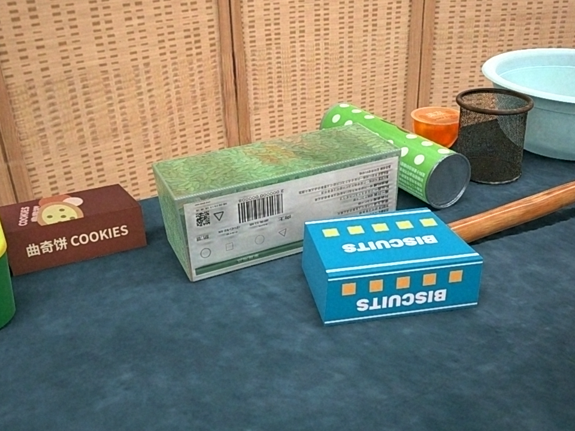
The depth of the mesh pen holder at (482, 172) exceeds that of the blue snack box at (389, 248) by 23 centimeters.
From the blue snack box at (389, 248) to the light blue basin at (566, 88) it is 60 centimeters.
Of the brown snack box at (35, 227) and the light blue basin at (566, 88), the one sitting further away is the light blue basin.
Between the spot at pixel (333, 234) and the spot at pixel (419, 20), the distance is 99 centimeters.
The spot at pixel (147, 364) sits 53 centimeters from the camera.
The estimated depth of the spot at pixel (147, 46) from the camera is 118 centimeters.
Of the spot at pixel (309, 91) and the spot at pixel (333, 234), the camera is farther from the spot at pixel (309, 91).
